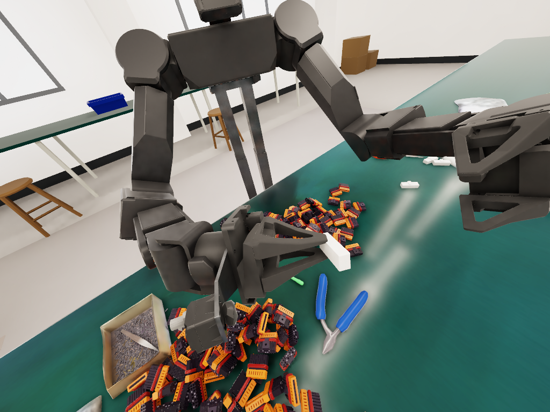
Question: Find the difference in distance from the camera, the point at 98,359 versus the white block at 336,249.
Options: 15 cm | 21 cm
Answer: 21 cm

Question: What depth would a depth sensor at the camera report for the point at 535,340?
Options: 31 cm | 17 cm | 55 cm | 100 cm
Answer: 31 cm

Question: How far is the point at 232,338 from me, looking through this camera?
Options: 11 cm | 19 cm | 32 cm | 55 cm
Answer: 32 cm

Question: depth check: the point at 428,377 beyond the point at 16,401?
Options: No | Yes
Answer: No

